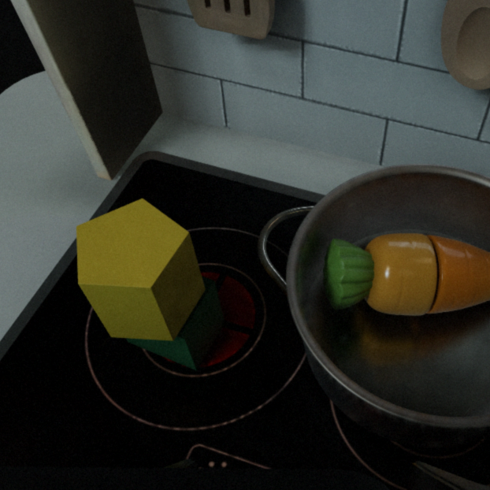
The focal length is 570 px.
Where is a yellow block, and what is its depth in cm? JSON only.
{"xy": [131, 265], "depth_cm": 19.4}
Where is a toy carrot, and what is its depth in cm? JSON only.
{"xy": [455, 260], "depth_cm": 25.0}
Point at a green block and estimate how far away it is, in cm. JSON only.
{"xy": [183, 345], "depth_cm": 23.5}
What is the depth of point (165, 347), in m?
0.247
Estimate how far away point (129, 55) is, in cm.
31.1
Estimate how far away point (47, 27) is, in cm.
24.7
